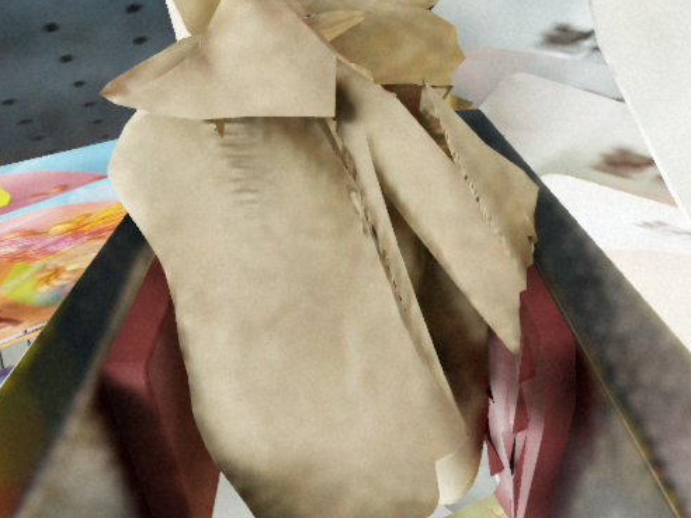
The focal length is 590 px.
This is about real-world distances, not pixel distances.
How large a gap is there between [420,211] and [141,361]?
0.073 ft

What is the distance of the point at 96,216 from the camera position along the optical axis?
10.64 inches

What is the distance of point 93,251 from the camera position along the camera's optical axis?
1.182 ft

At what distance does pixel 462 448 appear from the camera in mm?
55

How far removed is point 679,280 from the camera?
21.2cm

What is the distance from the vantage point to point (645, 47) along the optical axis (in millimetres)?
120

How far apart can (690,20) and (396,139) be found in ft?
0.365

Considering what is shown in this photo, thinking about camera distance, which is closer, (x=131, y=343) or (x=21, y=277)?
(x=131, y=343)

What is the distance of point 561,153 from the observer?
0.463 ft

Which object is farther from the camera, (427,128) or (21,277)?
(21,277)

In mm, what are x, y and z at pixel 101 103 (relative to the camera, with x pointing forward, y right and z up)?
(274, -117, 75)

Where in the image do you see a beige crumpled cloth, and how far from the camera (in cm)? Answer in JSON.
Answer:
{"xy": [339, 442], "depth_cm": 3.9}

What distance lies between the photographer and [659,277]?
0.210 meters

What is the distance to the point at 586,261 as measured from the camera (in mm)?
44

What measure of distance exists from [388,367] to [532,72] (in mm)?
111

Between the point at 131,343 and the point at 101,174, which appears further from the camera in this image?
the point at 101,174

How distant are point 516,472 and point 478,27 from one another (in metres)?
0.125

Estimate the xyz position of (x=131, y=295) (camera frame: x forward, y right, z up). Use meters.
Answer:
(0.044, -0.016, -0.003)
